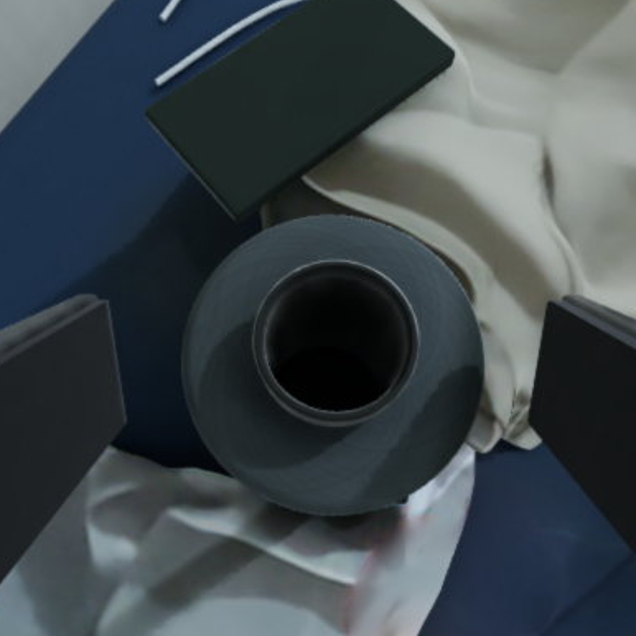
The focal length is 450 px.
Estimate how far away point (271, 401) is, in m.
0.10
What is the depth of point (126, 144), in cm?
29.0
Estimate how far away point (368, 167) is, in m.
0.18
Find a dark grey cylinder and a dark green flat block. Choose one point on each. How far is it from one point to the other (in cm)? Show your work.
Dark grey cylinder: at (277, 294), depth ≈ 9.3 cm
Dark green flat block: at (233, 106), depth ≈ 17.8 cm
Gap across the image ≈ 8.3 cm
Depth gap = 17.8 − 9.3 = 8.5 cm
Total distance = √(gap across the image² + depth gap²) = √(8.3² + 8.5²) = 11.9 cm
